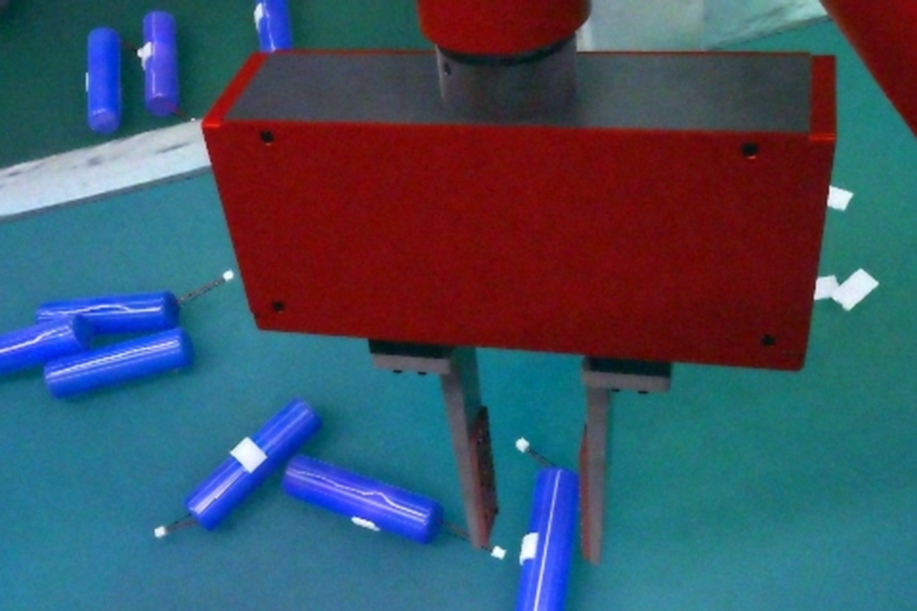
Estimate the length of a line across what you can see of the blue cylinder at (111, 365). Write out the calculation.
True size ≈ 6.9 cm
Edges: (45, 382), (192, 346)
Size in pixels = √((192 − 45)² + (382 − 346)²) = 151 px
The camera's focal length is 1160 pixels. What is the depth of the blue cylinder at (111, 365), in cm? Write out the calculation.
Distance from the camera = focal length × true size ÷ size in pixels = 1160 × 6.9 ÷ 151 = 53.0 cm
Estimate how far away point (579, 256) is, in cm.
31.1
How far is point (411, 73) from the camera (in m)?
0.320
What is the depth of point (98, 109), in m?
0.647
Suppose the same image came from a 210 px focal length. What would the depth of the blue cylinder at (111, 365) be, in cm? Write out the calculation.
Distance from the camera = focal length × true size ÷ size in pixels = 210 × 6.9 ÷ 151 = 9.6 cm
